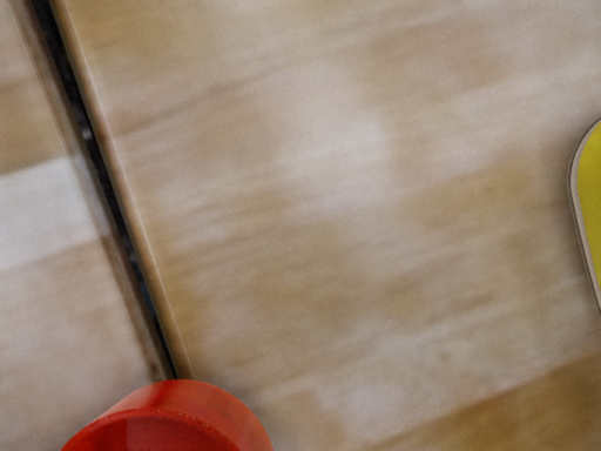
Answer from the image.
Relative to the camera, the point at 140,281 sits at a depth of 113.6 cm.
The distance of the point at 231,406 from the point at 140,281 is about 100.1 cm.
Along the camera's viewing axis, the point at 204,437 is 18.6 cm out.
